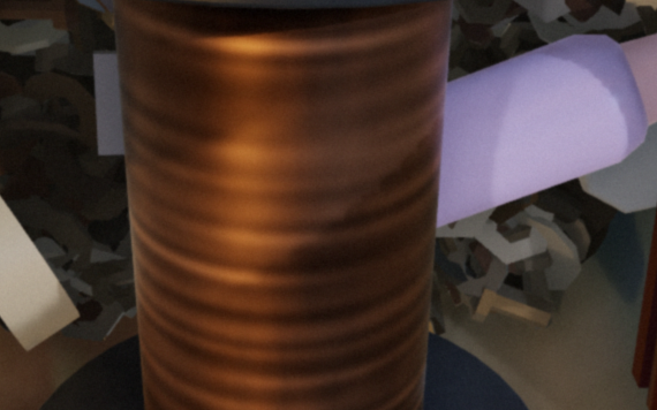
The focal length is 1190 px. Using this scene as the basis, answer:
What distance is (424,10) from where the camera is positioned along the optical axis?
89mm

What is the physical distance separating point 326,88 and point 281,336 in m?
0.022

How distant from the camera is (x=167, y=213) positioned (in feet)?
0.314

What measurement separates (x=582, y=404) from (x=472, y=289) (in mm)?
19

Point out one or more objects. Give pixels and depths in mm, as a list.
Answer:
- copper wire spool [318, 369]: 100 mm

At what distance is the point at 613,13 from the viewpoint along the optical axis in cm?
12.9

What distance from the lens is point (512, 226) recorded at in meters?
0.145

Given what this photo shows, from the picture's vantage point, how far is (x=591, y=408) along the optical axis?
0.140m

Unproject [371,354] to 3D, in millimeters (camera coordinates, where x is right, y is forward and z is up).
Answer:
(4, 102, -13)

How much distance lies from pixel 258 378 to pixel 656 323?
3.6 centimetres

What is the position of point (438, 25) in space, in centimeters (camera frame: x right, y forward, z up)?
(0.9, 9.2, 1.4)

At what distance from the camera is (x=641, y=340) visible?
79 millimetres

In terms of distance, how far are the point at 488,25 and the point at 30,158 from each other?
2.16 inches

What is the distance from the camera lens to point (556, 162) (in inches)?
4.75

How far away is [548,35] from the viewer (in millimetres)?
132
